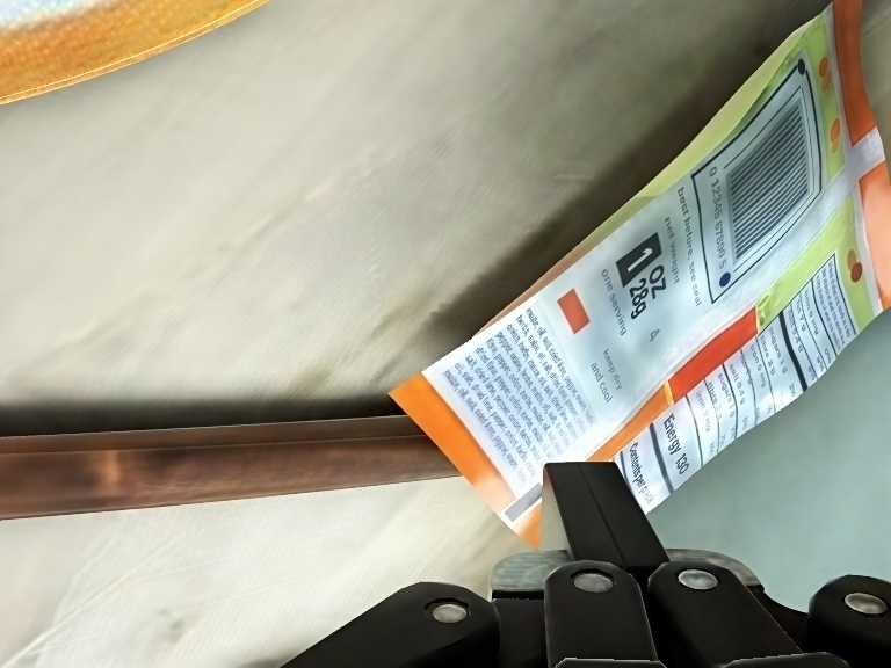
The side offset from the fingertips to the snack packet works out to 0.032 metres to the right.
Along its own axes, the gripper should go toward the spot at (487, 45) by 0.012 metres to the left and 0.076 metres up.
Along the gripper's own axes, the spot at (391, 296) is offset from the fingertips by 0.030 metres to the left, 0.024 metres up and 0.057 metres forward.
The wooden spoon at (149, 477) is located 0.080 metres from the end effector's fingertips.
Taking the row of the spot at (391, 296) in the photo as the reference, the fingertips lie below it.
